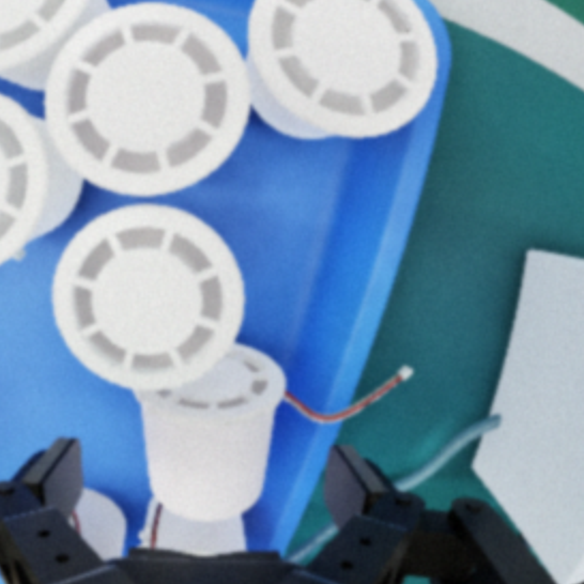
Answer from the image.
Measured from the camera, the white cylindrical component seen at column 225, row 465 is 14 cm away.
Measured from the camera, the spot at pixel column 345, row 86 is 12 cm away.
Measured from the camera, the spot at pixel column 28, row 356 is 17 cm away.
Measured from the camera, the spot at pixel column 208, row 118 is 12 cm away.
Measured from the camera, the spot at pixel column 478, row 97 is 19 cm away.
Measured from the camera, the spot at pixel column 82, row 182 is 16 cm away.
